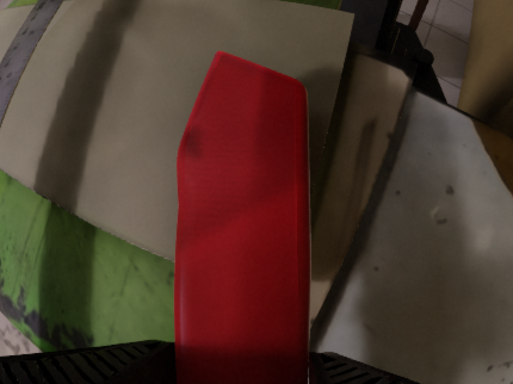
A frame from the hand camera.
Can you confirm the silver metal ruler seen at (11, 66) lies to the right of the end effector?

no

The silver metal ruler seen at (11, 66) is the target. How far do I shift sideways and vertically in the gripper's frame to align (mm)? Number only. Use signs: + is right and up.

-110, 88

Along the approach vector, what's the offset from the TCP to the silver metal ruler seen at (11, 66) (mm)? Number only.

21

